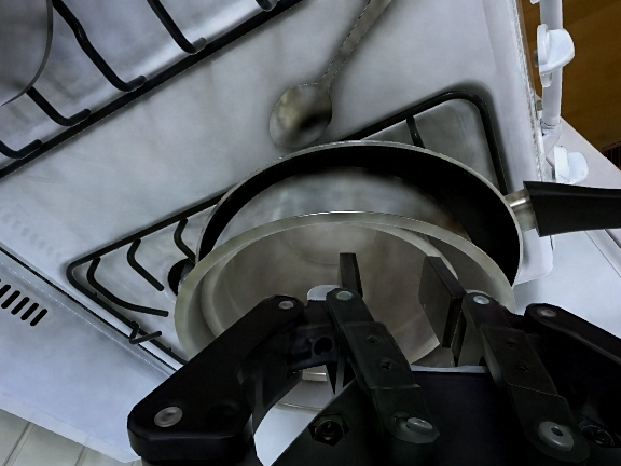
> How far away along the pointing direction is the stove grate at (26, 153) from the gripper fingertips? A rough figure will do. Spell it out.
six inches
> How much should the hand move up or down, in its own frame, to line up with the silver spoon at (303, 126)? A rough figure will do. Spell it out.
up by two inches
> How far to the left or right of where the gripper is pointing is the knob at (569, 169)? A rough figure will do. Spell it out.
right by nine inches
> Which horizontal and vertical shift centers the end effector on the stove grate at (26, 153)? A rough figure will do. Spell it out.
left by ten inches / up by one inch
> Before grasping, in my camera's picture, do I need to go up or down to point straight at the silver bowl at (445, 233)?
up
